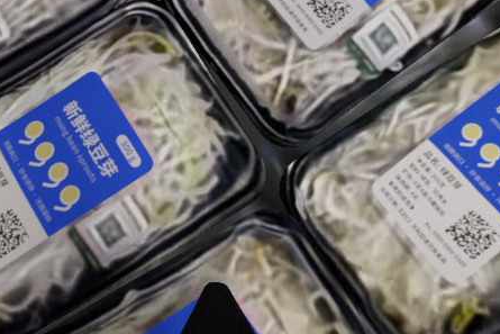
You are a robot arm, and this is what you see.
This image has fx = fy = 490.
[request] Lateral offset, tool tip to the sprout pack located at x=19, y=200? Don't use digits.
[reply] left: ninety-two millimetres
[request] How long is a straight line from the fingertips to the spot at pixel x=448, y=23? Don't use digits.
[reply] two hundred twenty-eight millimetres
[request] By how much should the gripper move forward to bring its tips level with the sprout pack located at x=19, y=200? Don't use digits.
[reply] one hundred thirteen millimetres
